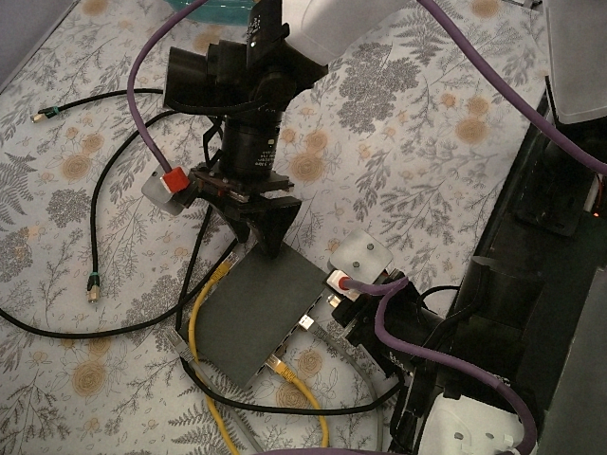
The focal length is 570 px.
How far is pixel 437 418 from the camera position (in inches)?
13.54

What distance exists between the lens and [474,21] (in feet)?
2.685

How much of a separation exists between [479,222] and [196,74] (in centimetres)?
37.7

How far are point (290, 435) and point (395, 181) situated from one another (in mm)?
331

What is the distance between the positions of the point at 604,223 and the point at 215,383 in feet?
1.616

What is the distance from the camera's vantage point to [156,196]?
535mm

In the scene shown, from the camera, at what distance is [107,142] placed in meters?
0.784

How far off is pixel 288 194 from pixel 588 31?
1.258ft

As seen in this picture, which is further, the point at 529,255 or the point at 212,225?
the point at 212,225

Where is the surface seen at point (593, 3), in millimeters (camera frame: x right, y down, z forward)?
(219, -169, 430)

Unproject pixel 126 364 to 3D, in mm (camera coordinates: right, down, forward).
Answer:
(-204, 158, 656)

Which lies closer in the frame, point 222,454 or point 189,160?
point 222,454

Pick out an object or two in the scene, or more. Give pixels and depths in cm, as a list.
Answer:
- grey ethernet cable [330,340]: 63.4 cm
- yellow plug [284,372]: 62.1 cm
- dark grey network switch [277,294]: 64.9 cm
- yellow ethernet cable [191,338]: 62.7 cm

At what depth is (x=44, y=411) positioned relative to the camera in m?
0.642

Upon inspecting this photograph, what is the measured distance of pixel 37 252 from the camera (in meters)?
0.724

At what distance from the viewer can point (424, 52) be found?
0.803m

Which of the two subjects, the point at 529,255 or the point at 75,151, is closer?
the point at 529,255

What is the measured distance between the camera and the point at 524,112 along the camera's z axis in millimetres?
359
